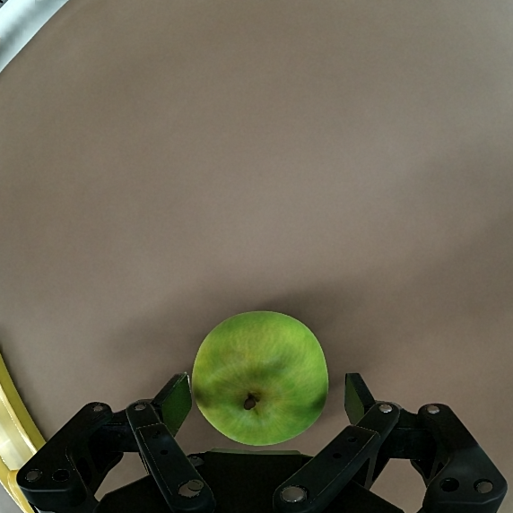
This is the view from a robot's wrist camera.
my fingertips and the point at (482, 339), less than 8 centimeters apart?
no
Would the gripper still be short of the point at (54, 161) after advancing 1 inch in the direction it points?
yes
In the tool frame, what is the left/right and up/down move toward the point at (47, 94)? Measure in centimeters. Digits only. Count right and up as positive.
[-25.4, 26.2]
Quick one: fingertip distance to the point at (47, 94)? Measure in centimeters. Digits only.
36.8
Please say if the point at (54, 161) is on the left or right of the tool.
left
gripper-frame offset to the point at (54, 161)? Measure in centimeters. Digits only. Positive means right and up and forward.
[-21.5, 17.0, 4.9]
